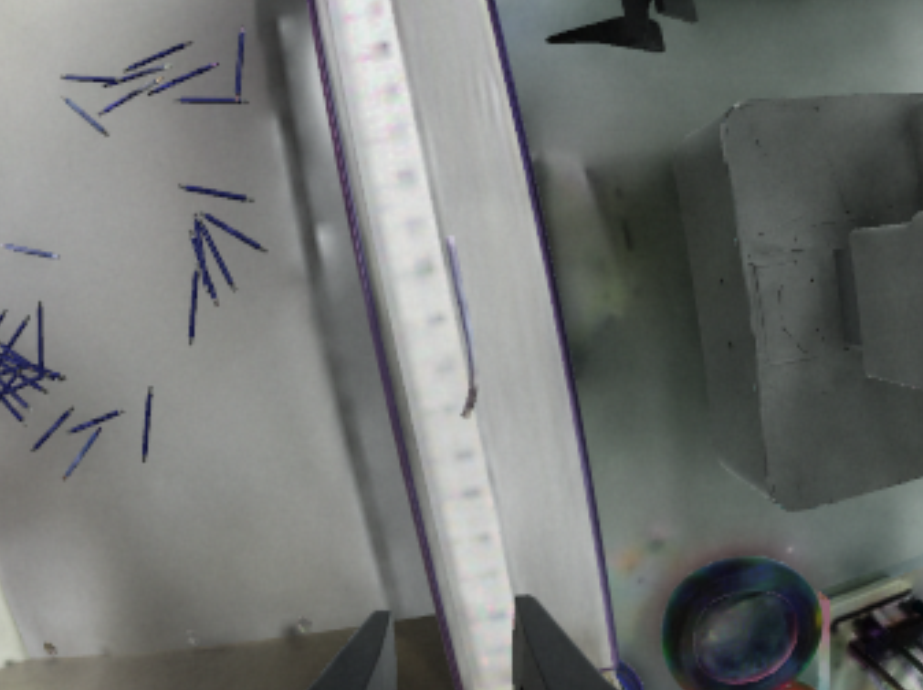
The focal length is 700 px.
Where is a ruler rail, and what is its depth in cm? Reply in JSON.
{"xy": [417, 171], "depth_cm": 14.2}
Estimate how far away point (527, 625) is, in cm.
9.1
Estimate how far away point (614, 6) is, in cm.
92.7
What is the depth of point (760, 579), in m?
0.993
